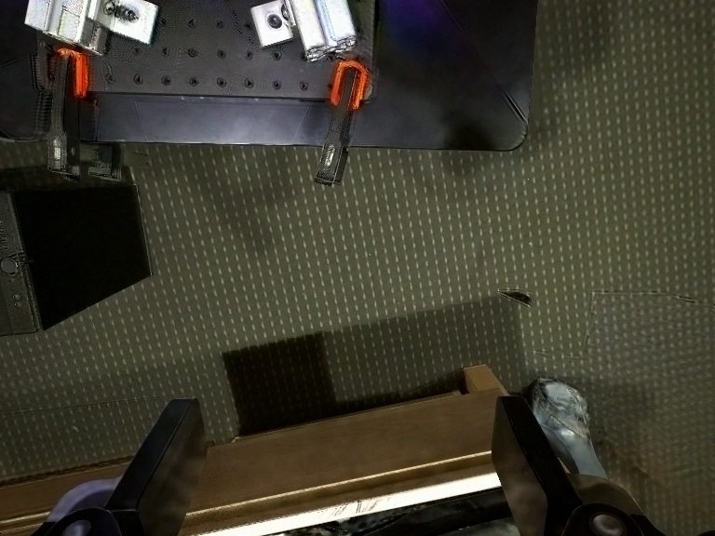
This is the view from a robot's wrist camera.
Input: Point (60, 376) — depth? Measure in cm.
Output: Looks like 127.8 centimeters.
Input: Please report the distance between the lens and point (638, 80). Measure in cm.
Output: That's 120.0 centimeters.
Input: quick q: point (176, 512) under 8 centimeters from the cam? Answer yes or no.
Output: No
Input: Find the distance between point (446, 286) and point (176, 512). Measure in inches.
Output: approx 47.2 inches
